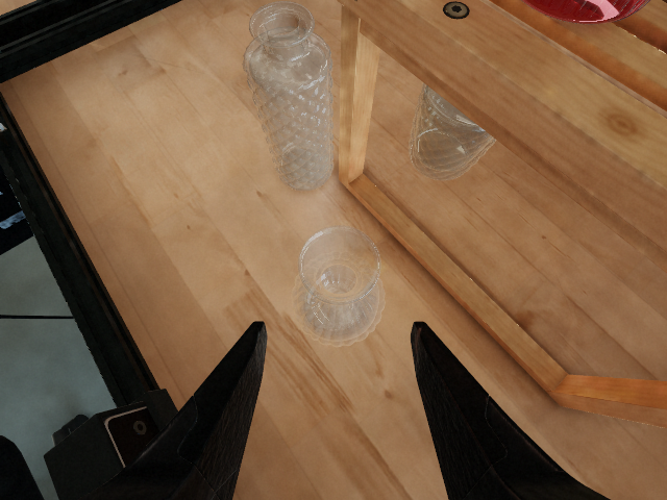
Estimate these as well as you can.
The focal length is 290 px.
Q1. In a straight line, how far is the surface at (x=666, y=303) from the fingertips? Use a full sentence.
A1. From the fingertips, the distance to the surface at (x=666, y=303) comes to 0.294 m.

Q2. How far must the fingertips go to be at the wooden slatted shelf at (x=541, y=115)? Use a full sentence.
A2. Distance from the claw tips to the wooden slatted shelf at (x=541, y=115) is estimated at 0.104 m.

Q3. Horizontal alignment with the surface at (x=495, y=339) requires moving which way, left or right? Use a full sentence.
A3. In this image, the surface at (x=495, y=339) sits on the gripper's right.

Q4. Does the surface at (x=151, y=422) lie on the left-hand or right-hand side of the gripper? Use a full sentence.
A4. With the gripper as reference, the surface at (x=151, y=422) sits to the left.

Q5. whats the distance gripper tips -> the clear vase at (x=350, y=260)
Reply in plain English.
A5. Distance from the fingertips to the clear vase at (x=350, y=260): 0.046 m.

